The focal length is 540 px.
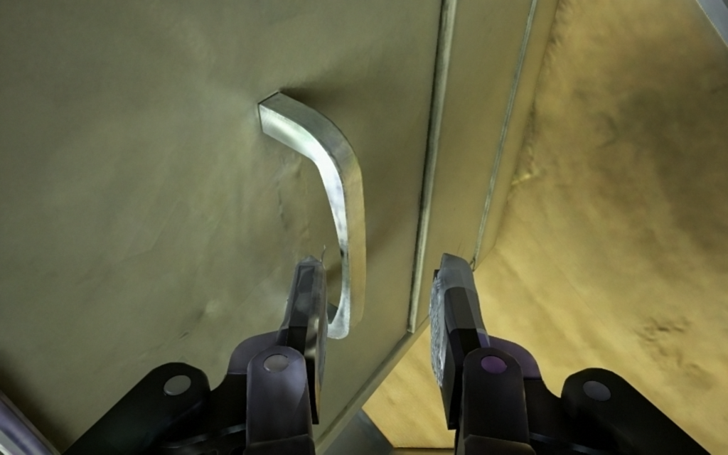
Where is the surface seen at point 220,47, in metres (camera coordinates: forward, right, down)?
(0.128, -0.034, -0.043)

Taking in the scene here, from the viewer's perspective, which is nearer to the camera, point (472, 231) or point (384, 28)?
point (384, 28)

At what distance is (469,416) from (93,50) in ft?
0.326

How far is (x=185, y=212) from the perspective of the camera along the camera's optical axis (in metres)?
0.142

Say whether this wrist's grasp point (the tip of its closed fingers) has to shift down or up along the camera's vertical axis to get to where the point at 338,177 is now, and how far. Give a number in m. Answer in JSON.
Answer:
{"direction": "up", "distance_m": 0.030}

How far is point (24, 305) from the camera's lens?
0.115 m

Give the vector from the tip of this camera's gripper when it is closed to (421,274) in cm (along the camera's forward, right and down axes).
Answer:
(16.3, 3.0, 1.1)

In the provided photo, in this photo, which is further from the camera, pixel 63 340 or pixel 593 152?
pixel 593 152

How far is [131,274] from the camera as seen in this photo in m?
0.136

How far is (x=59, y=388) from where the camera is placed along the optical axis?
0.437 feet

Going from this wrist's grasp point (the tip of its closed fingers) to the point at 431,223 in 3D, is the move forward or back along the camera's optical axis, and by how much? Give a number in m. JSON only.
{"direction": "forward", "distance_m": 0.138}

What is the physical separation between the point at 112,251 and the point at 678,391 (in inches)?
16.83

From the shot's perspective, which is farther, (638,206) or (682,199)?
(638,206)

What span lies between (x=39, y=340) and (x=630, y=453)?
4.91 inches

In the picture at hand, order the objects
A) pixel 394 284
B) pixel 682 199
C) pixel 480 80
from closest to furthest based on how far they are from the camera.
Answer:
pixel 480 80 → pixel 394 284 → pixel 682 199

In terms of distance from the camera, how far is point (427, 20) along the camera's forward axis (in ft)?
0.661

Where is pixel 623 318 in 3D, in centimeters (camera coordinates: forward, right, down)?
(40.2, 19.4, 6.8)

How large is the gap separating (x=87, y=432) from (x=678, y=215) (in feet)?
1.116

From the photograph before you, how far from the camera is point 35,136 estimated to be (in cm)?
10.1

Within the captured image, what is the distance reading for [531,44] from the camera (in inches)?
11.54

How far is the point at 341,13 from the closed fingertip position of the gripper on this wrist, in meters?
0.081

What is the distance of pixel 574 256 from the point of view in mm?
397

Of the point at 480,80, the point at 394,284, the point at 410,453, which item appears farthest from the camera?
the point at 410,453

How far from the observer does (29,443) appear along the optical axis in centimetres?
13.0

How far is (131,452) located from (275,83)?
0.098 m

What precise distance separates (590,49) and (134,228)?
0.901ft

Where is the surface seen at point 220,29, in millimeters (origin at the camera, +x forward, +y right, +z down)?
(125, -34, -46)
